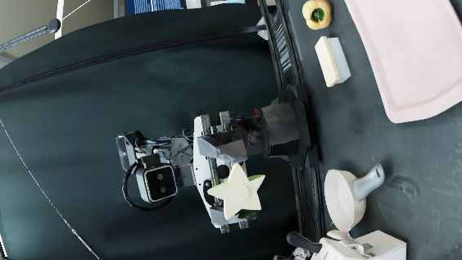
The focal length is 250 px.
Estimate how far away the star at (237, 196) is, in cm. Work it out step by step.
Actual span ~ 4.4 cm
Endpoints: (224, 210), (260, 174)
Span in pixels = sqrt((260 - 224)**2 + (210 - 174)**2) = 51 px
Distance = focal length * actual span / span in pixels = 250 * 4.4 / 51 = 21.6 cm
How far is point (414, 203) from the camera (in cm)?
22.3
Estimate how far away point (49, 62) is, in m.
0.791
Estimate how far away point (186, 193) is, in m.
0.752
